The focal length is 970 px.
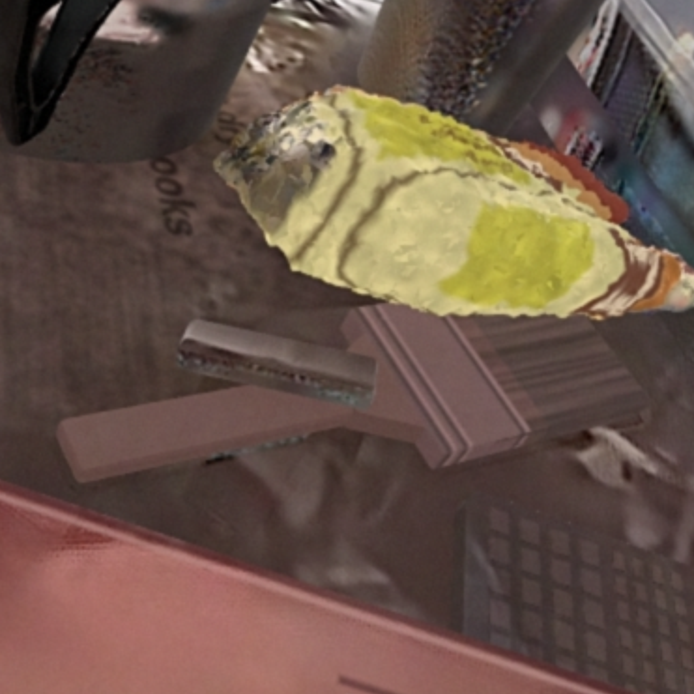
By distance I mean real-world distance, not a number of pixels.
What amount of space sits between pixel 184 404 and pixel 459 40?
24.6 centimetres

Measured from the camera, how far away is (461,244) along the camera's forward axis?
1.264 ft

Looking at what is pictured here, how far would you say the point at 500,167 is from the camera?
438mm

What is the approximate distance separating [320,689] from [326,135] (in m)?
0.230

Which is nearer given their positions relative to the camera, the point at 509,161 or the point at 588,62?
the point at 509,161

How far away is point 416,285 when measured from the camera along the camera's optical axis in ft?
1.255

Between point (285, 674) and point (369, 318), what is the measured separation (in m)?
0.182

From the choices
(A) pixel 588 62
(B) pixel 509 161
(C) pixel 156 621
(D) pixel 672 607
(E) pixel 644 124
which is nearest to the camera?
(C) pixel 156 621

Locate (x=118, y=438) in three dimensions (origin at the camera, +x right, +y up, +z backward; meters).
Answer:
(-0.074, -0.030, -0.310)

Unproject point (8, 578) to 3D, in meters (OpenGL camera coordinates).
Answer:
(-0.085, -0.058, -0.231)

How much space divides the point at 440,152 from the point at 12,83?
7.88 inches

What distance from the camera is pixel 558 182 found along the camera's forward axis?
18.28 inches

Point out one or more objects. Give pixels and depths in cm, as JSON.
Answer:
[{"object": "yellow snack packet", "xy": [423, 174], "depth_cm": 39.4}, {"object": "small rectangular bar", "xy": [249, 367], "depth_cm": 34.6}]

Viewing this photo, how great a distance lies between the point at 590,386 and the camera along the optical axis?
1.399 feet

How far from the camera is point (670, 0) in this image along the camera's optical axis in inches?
21.94

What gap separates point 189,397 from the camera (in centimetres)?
33.5

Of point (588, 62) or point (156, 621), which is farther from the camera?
point (588, 62)

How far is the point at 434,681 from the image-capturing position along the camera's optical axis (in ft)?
0.864
